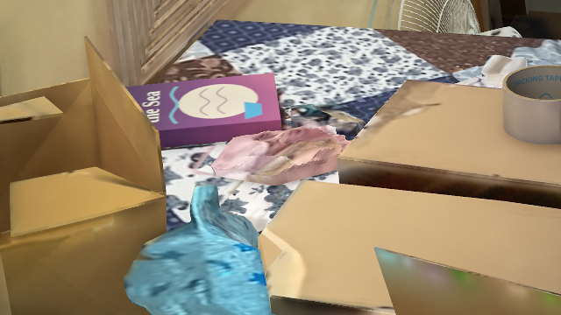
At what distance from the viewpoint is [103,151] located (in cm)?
149.8

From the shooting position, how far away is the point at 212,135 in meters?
1.686

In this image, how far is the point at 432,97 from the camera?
1463mm

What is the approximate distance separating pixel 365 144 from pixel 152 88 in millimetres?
473

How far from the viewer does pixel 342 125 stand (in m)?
1.687

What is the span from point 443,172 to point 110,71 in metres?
0.325

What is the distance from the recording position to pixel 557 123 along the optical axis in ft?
4.414

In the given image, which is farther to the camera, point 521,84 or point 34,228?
point 521,84

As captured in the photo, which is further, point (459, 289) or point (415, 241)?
point (415, 241)

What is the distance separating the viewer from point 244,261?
121.4cm

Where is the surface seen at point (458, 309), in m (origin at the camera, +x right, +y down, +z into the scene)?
(0.123, 0.106, 1.030)

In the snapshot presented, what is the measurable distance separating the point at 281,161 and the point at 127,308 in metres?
0.354

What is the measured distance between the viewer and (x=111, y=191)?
1262 millimetres

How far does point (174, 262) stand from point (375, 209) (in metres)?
0.179

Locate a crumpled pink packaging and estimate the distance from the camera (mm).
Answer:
[273,149], 1619 mm

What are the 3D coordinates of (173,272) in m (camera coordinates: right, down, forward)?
(-0.087, 0.094, 1.213)

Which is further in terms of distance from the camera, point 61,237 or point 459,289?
point 61,237

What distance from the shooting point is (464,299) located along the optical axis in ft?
3.353
